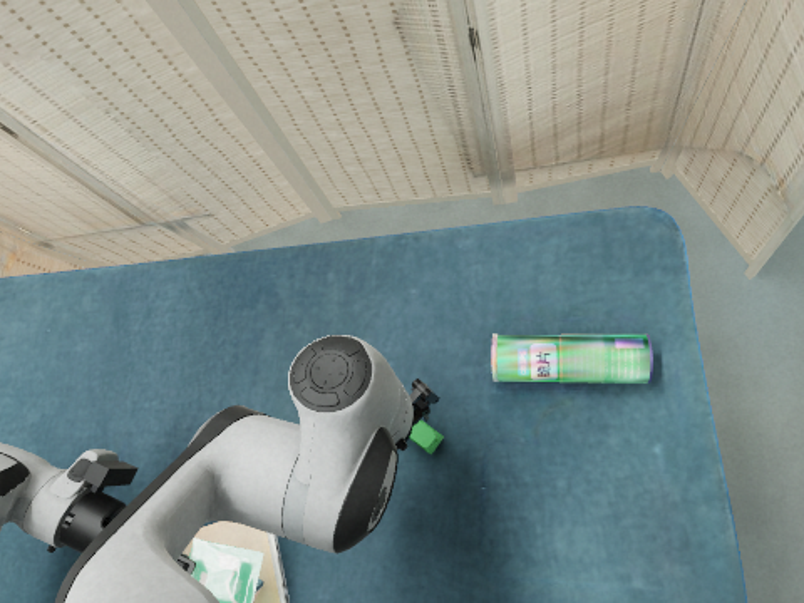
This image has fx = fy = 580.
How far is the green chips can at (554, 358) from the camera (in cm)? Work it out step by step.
Real size ≈ 20.1 cm
Endpoints: (497, 358), (652, 358)
Size in the image = 652 - 497 = 155 px
Depth = focal length * real size / size in the image = 580 * 20.1 / 155 = 75.2 cm
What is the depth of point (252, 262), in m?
1.044
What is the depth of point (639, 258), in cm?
87.2
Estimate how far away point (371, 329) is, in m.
0.941
